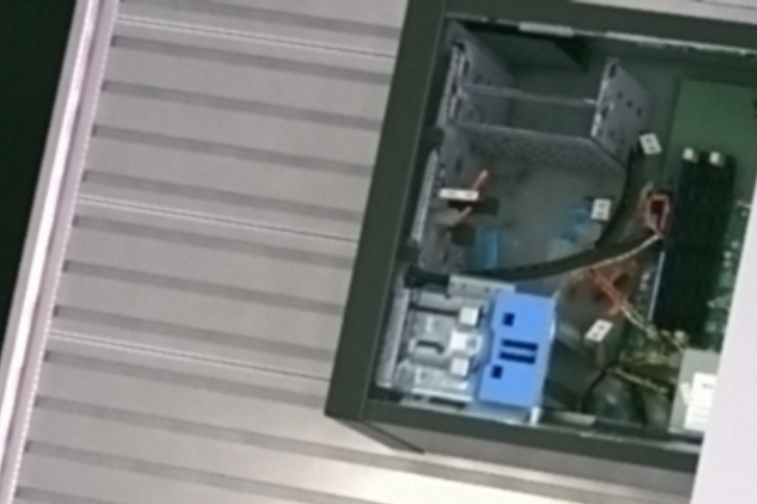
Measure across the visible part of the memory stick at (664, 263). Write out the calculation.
Real size: about 13.5 cm
Edge pixels: (653, 323), (685, 162)
Apparent size = sqrt((685 - 653)^2 + (323 - 162)^2) = 164 px
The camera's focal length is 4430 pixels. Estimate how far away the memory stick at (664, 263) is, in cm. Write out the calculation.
Distance from the camera = focal length * real size / apparent size = 4430 * 13.5 / 164 = 364.7 cm
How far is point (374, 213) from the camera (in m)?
3.558
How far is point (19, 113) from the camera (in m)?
4.797
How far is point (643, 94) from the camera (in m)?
3.639
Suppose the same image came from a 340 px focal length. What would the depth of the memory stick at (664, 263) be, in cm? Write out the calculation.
Distance from the camera = focal length * real size / apparent size = 340 * 13.5 / 164 = 28.0 cm
